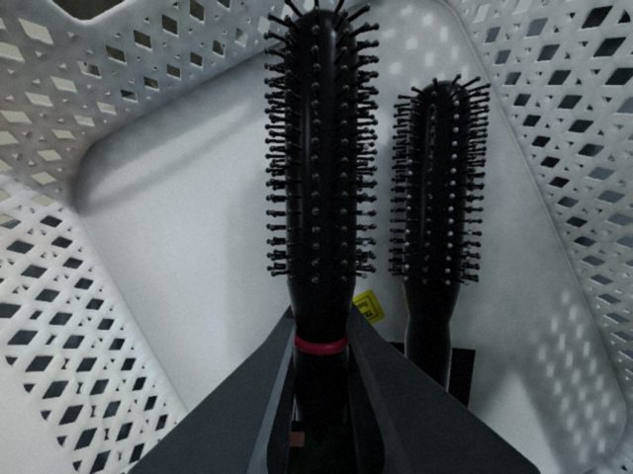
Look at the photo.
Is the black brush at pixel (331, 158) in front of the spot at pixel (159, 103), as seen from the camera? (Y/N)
Y

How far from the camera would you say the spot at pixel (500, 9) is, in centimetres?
The spot at pixel (500, 9) has a depth from the camera of 11.6 centimetres.

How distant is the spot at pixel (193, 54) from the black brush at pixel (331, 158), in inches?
A string stretched from the black brush at pixel (331, 158) to the spot at pixel (193, 54) would measure 23.0 inches.

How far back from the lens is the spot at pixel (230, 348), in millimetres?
The spot at pixel (230, 348) is at a depth of 146 millimetres.

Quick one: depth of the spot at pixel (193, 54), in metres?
In this image, the depth of the spot at pixel (193, 54) is roughly 0.492 metres.

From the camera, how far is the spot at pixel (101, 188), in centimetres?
The z-distance from the camera to the spot at pixel (101, 188) is 13.8 centimetres.

